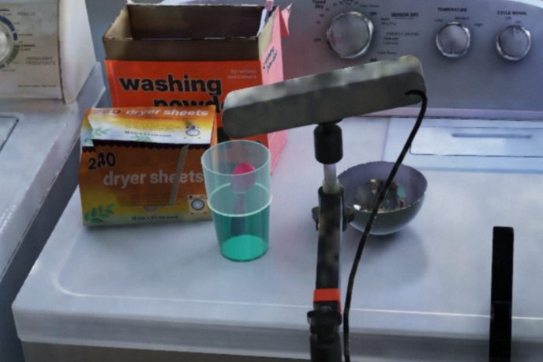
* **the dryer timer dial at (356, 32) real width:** 0.07 m
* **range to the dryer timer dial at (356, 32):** 1.90 m
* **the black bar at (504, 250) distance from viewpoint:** 1.45 m
